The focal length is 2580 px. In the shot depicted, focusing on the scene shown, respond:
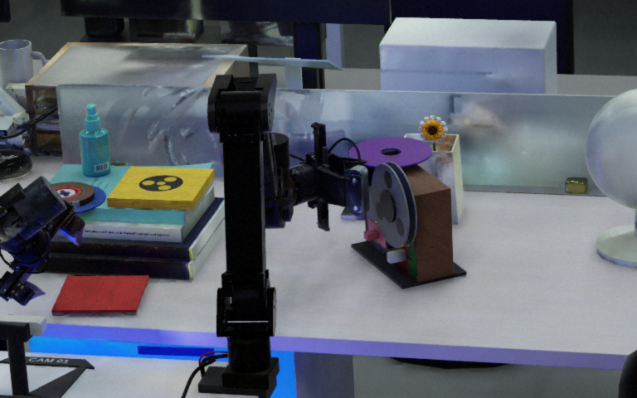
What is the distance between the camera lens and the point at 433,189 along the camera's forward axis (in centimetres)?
391.1

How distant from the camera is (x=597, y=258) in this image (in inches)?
158.11

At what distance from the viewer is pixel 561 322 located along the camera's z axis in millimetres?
3802

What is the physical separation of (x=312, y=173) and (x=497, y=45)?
566 millimetres

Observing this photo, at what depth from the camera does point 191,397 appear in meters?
3.63

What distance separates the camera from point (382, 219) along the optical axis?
3.94 meters

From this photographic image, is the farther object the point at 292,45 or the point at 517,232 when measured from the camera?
the point at 292,45

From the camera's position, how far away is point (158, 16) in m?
4.54

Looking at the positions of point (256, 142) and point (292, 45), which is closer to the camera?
point (256, 142)

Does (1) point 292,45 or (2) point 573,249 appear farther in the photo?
(1) point 292,45

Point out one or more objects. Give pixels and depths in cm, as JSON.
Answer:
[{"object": "white book", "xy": [106, 229], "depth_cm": 405.0}, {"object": "red rectangular panel", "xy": [84, 288], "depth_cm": 397.5}, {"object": "flange", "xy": [409, 146], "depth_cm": 404.1}, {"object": "brown wooden stand", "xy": [402, 222], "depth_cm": 386.9}, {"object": "black book", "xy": [128, 246], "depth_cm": 402.8}]

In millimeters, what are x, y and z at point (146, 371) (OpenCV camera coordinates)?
(-248, 248, 3719)

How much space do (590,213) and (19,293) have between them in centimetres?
96.3

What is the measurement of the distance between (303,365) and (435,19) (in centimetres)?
78.3

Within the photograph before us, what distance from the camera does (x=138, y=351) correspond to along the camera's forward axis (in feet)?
12.98

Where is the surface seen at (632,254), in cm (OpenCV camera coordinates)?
(48.6, 8.5, 398.5)

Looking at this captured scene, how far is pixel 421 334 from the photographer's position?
149.02 inches

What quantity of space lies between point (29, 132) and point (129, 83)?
20.1 cm
